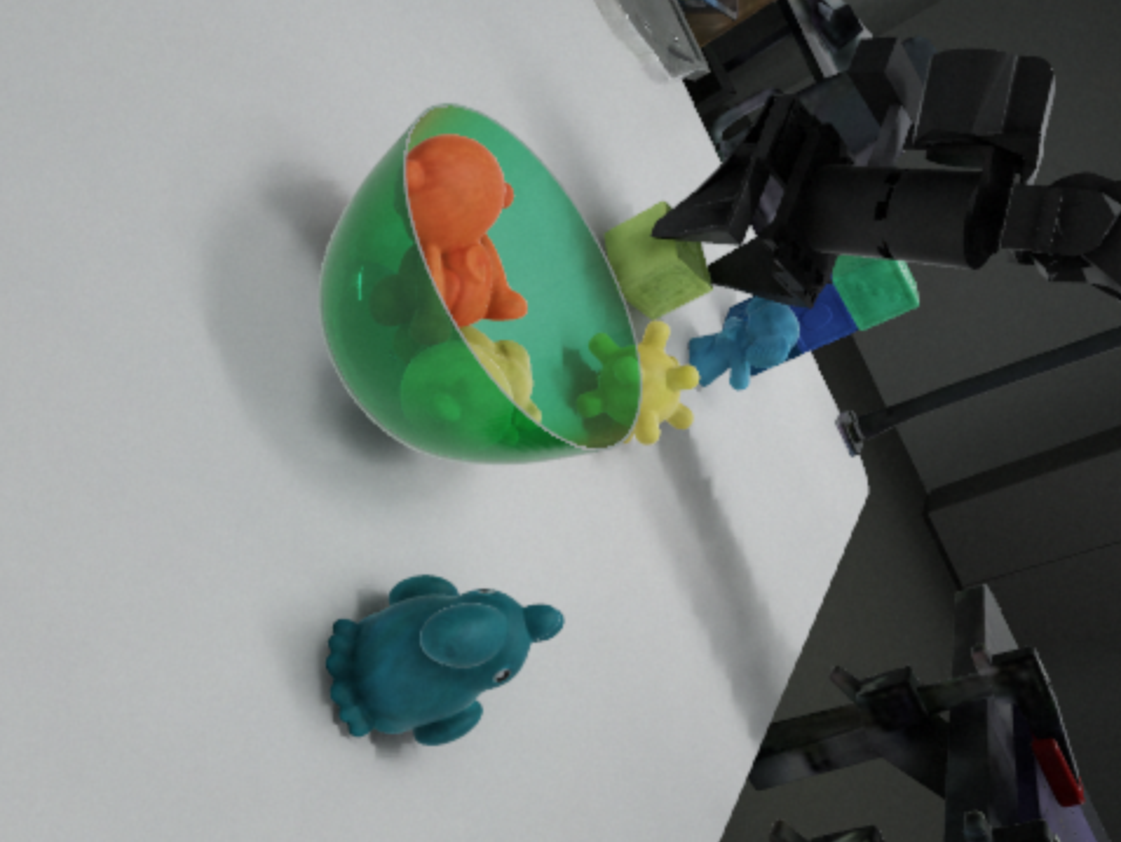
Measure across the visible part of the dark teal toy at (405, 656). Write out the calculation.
Real size ≈ 6.6 cm
Edges: (328, 646), (517, 672)
Size in the image = sqrt((517 - 328)^2 + (672 - 646)^2) = 191 px
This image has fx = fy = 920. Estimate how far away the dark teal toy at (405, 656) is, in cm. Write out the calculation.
Distance from the camera = focal length * real size / size in the image = 920 * 6.6 / 191 = 31.8 cm
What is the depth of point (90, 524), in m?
0.260
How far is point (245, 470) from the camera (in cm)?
31.4
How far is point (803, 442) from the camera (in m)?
0.908
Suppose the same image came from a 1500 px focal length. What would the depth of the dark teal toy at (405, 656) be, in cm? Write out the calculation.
Distance from the camera = focal length * real size / size in the image = 1500 * 6.6 / 191 = 51.8 cm
